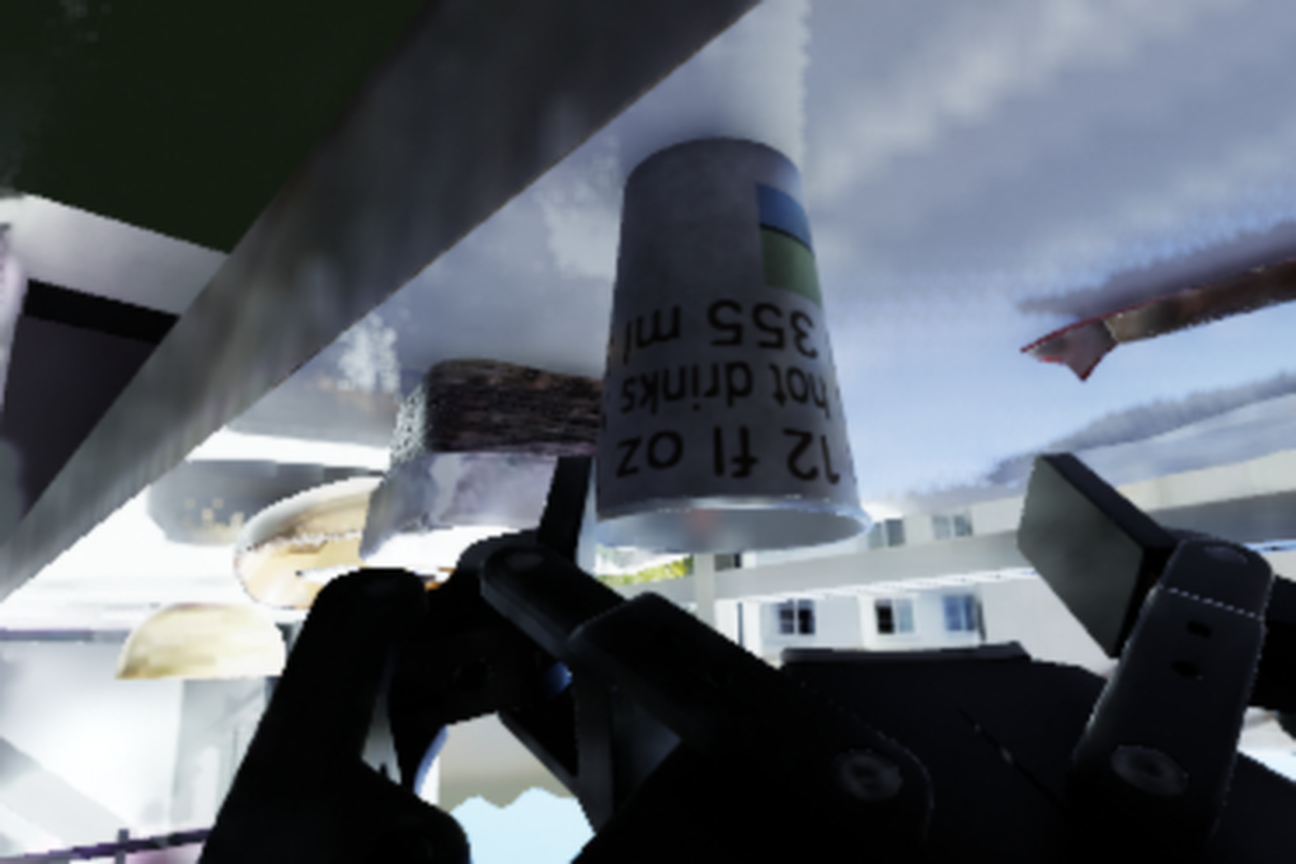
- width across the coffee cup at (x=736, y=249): 6.6 cm.
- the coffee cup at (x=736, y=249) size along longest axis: 13.4 cm.
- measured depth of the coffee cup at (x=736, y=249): 22.5 cm.
